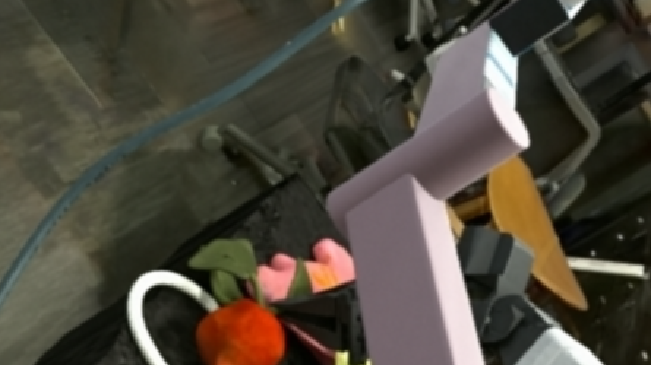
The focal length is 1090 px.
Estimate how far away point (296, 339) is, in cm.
121.8
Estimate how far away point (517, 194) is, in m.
2.495
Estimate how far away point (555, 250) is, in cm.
252.7
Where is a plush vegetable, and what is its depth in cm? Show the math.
Location: (258, 343)
Edge pixels: (197, 329), (277, 320)
Apparent span = sqrt((277 - 197)^2 + (329 - 320)^2) = 81 px
Physical span: about 7.8 cm
Depth = focal length * physical span / apparent span = 1090 * 7.8 / 81 = 105.0 cm
